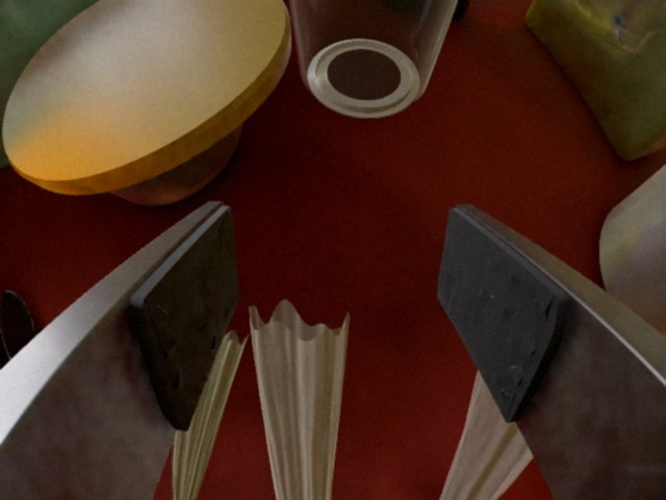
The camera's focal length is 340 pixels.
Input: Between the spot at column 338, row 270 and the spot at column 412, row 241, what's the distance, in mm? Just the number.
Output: 35
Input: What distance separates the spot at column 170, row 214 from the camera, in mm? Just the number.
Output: 149
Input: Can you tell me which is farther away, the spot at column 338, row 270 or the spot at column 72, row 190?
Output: spot at column 338, row 270
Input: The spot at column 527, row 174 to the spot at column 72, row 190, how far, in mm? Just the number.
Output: 199
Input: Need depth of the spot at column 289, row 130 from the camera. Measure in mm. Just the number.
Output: 160
